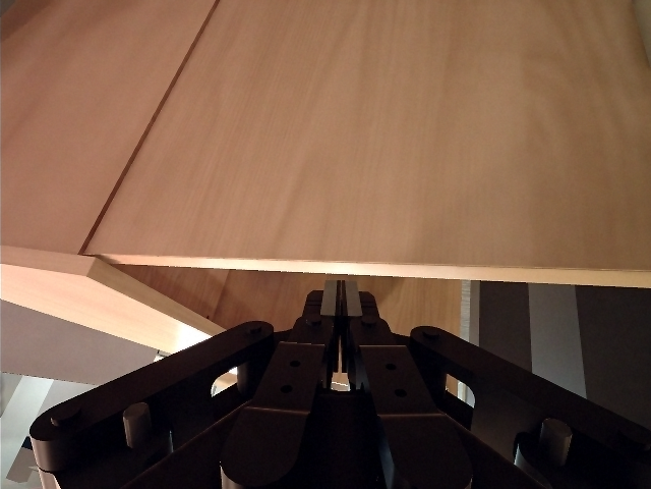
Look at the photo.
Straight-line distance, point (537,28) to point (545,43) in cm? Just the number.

1.8

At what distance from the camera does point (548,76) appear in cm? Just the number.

21.9

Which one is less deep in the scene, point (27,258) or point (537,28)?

point (537,28)

